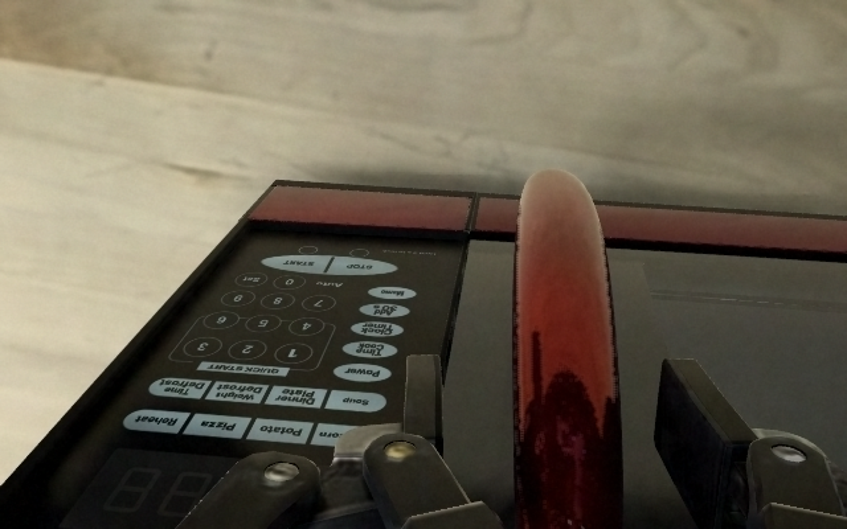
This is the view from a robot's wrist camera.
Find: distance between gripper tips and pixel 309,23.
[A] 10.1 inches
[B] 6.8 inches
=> [A] 10.1 inches
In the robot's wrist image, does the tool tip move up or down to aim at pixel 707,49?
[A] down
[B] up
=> [B] up
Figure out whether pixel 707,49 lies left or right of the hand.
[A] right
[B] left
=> [A] right
